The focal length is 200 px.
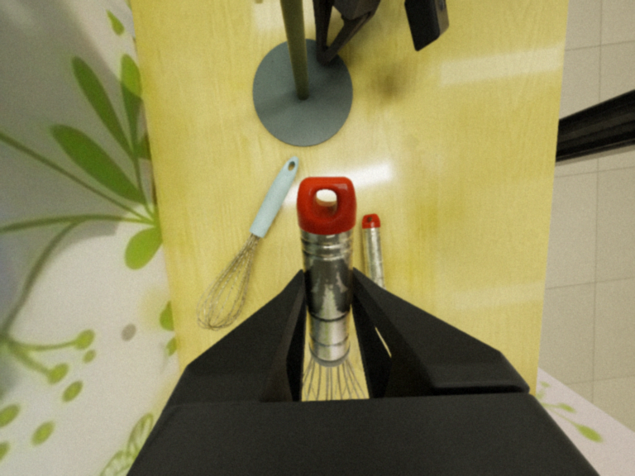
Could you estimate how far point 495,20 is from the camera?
27.3cm

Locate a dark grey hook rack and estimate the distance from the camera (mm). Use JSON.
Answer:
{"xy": [288, 74], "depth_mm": 275}

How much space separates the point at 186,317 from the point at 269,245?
7.10 inches

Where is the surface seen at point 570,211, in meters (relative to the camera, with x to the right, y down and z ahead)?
(1.340, -0.143, 1.044)

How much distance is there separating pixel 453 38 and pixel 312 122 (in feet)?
0.746

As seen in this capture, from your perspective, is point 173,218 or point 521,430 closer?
point 521,430

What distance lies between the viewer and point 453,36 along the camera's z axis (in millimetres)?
275

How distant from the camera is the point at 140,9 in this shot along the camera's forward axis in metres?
0.268

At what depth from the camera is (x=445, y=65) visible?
279mm

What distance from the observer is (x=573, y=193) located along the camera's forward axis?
3.393 feet

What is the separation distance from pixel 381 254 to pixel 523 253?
9.28 inches

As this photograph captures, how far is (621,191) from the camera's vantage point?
3.395 ft

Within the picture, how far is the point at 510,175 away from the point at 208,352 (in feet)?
1.381

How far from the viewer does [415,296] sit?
316 millimetres

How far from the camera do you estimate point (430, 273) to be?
312 mm

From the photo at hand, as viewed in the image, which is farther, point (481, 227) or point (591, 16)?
point (591, 16)

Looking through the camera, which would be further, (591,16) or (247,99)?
(591,16)

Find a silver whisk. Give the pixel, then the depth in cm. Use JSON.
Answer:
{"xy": [331, 221], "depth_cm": 7.8}

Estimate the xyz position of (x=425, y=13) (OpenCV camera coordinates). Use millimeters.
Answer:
(97, -202, 177)
